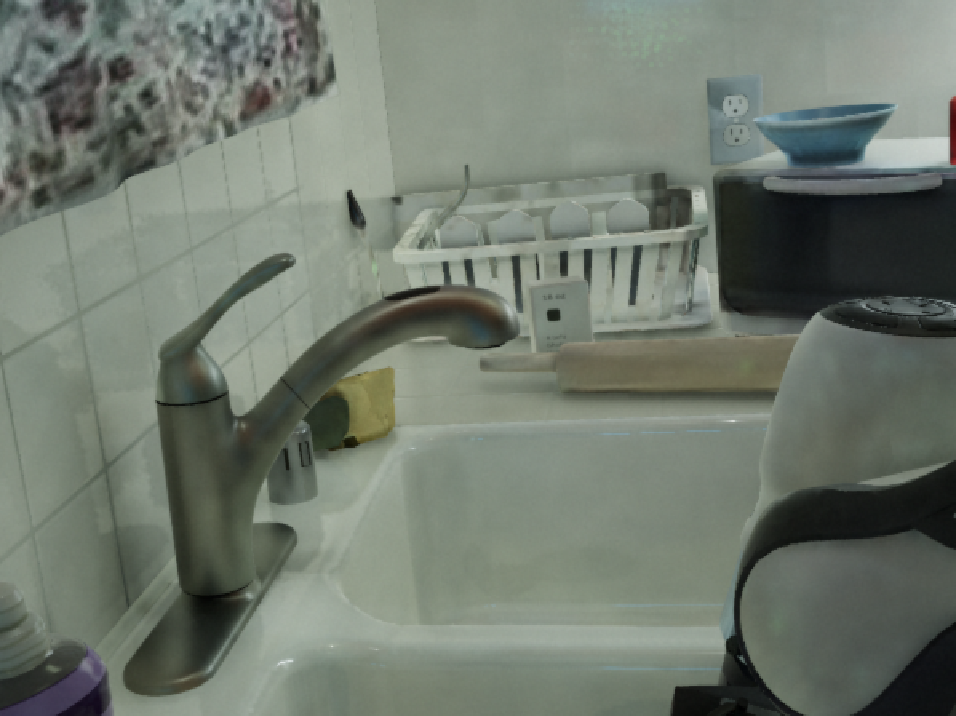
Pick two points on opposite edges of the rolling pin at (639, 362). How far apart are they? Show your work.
Actual size ~ 5.1 cm
Opposite edges: (639, 340), (641, 391)
Size in the image = sqrt((641 - 639)**2 + (391 - 340)**2) = 51 px
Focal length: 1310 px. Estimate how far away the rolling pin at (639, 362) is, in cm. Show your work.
Depth = focal length * actual size / size in the image = 1310 * 5.1 / 51 = 131.0 cm
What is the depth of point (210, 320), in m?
0.90
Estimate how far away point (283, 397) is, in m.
0.92
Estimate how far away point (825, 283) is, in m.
1.33
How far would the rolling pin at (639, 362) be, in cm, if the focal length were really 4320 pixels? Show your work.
Depth = focal length * actual size / size in the image = 4320 * 5.1 / 51 = 432.0 cm
